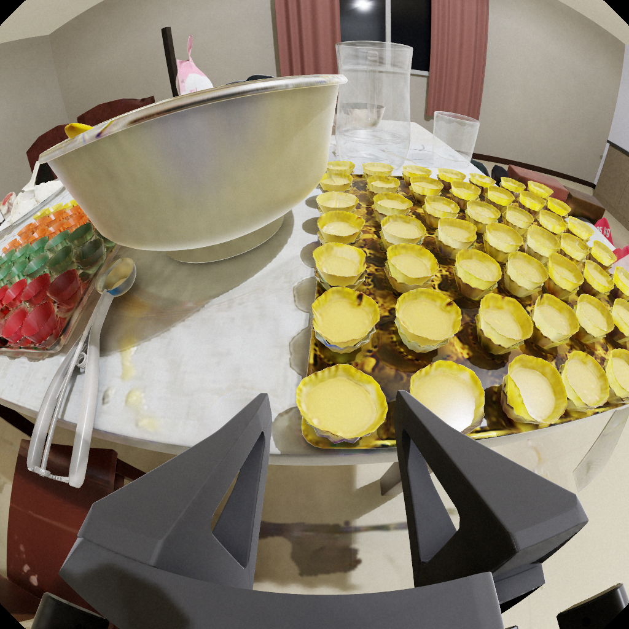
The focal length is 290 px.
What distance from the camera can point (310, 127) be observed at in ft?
0.54

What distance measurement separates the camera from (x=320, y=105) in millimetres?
158

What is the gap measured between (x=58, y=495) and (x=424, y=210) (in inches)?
34.55

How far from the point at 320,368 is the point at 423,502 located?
10.5 cm

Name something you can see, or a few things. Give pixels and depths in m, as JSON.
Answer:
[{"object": "clear drinking glass", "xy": [453, 150], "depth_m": 0.396}, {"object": "pink flour bag", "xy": [194, 75], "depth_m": 0.298}, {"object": "filled baking cup", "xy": [330, 398], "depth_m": 0.141}, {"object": "silver metal batter scoop", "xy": [117, 276], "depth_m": 0.244}]

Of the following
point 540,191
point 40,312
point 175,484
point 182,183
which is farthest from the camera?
point 540,191

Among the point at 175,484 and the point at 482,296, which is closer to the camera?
the point at 175,484

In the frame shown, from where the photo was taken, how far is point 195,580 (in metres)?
0.03

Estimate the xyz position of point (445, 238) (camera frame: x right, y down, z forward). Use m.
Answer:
(0.111, -0.064, 0.228)

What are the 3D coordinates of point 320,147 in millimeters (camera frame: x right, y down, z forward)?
(5, -123, 194)

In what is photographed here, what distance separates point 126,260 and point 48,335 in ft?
0.34

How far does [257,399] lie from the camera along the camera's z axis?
0.321ft

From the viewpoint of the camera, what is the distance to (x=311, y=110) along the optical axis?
15.3cm

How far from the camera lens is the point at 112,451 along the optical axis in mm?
492

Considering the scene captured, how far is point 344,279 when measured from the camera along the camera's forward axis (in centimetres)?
19.4

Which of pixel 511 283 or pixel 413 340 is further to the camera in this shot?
pixel 511 283

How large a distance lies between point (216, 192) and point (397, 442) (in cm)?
16.0

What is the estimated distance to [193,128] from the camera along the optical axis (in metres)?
0.12
